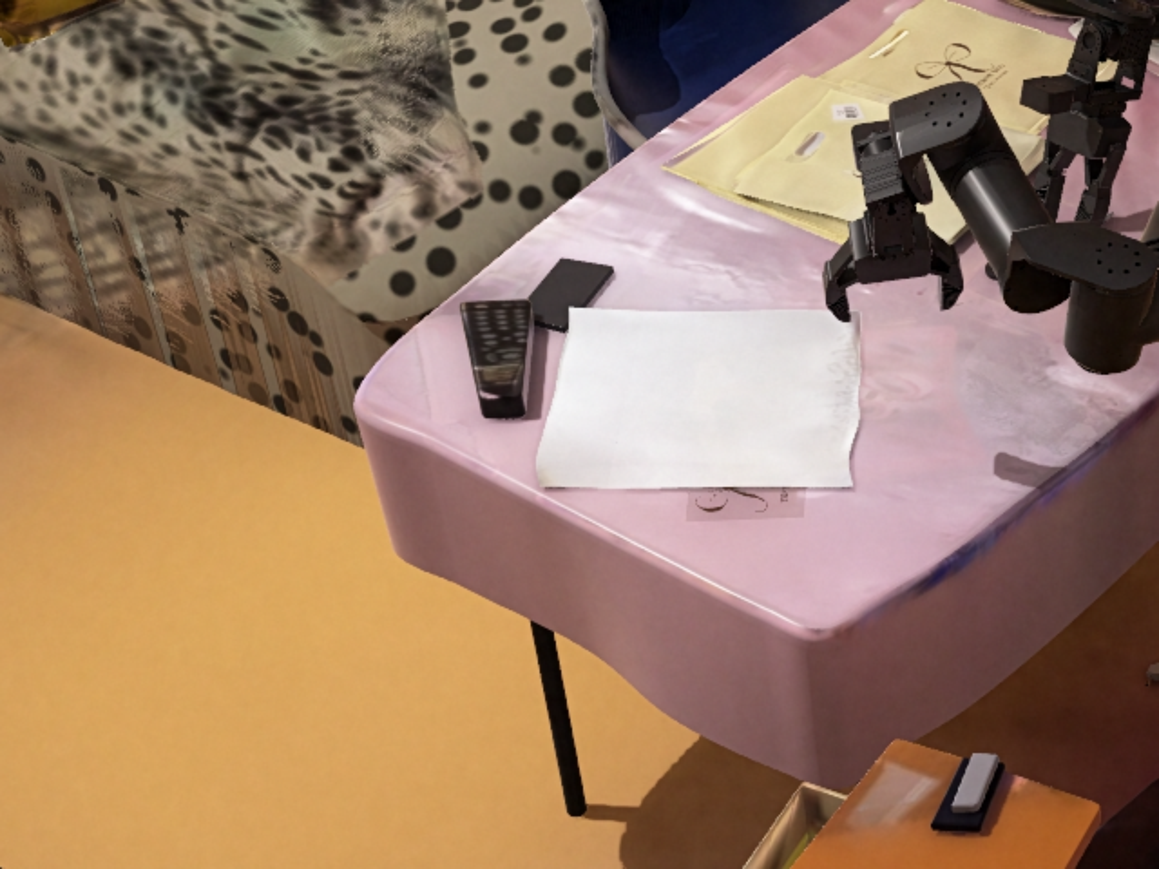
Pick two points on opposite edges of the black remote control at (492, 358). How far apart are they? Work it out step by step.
True size ≈ 7.2 cm
Endpoints: (469, 358), (530, 358)
Size in pixels = 530 − 469 = 61 px
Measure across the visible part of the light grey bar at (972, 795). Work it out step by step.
True size ≈ 4.8 cm
Endpoints: (949, 785), (990, 804)
Size in pixels = √((990 − 949)² + (804 − 785)²) = 45 px
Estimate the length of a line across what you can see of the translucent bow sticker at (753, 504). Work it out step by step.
True size ≈ 12.8 cm
Endpoints: (688, 504), (803, 504)
Size in pixels = 803 − 688 = 115 px
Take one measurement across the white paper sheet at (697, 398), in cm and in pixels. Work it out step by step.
True size ≈ 35.2 cm
Endpoints: (554, 397), (858, 400)
Size in pixels = √((858 − 554)² + (400 − 397)²) = 304 px
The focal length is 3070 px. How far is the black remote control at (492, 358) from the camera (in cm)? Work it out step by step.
Distance from the camera = focal length × true size / size in pixels = 3070 × 7.2 / 61 = 362.4 cm
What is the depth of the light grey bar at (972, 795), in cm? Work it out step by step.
Distance from the camera = focal length × true size / size in pixels = 3070 × 4.8 / 45 = 327.5 cm
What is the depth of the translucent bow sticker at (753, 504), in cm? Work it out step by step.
Distance from the camera = focal length × true size / size in pixels = 3070 × 12.8 / 115 = 341.7 cm
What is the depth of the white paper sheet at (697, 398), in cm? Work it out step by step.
Distance from the camera = focal length × true size / size in pixels = 3070 × 35.2 / 304 = 355.5 cm
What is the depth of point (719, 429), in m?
3.48
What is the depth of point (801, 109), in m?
3.96
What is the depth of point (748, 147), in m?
3.91
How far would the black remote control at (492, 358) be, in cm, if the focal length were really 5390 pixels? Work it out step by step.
Distance from the camera = focal length × true size / size in pixels = 5390 × 7.2 / 61 = 636.2 cm
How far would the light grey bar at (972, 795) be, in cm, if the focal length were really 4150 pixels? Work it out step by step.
Distance from the camera = focal length × true size / size in pixels = 4150 × 4.8 / 45 = 442.7 cm
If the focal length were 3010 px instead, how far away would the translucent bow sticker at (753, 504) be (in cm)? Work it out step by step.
Distance from the camera = focal length × true size / size in pixels = 3010 × 12.8 / 115 = 335.0 cm
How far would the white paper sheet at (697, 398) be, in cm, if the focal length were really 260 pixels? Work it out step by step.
Distance from the camera = focal length × true size / size in pixels = 260 × 35.2 / 304 = 30.1 cm
